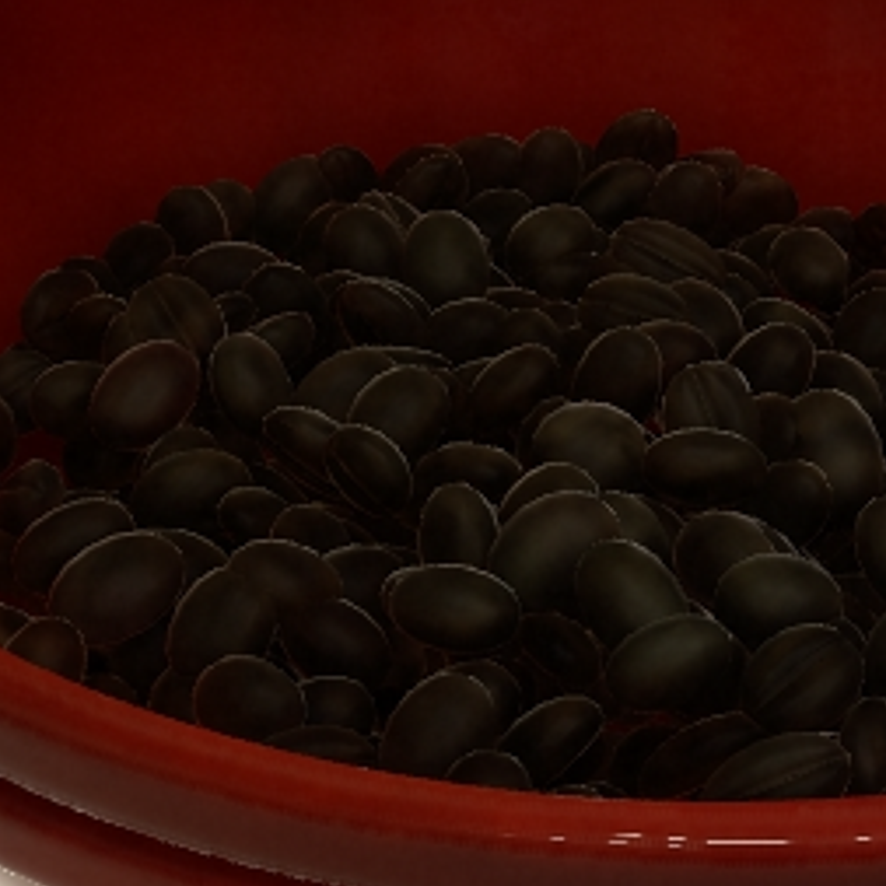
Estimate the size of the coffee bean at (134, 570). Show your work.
Actual span ≈ 1.0 cm
Endpoints: (77, 628), (166, 539)
Span in the image = √((166 − 77)² + (628 − 539)²) = 126 px
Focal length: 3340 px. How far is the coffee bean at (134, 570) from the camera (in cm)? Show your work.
Distance = focal length × actual span ÷ span in the image = 3340 × 1.0 ÷ 126 = 26.5 cm
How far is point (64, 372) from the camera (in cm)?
29.1
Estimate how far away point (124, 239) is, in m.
0.311
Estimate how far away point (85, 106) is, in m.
0.312
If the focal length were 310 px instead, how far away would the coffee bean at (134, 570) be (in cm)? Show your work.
Distance = focal length × actual span ÷ span in the image = 310 × 1.0 ÷ 126 = 2.5 cm
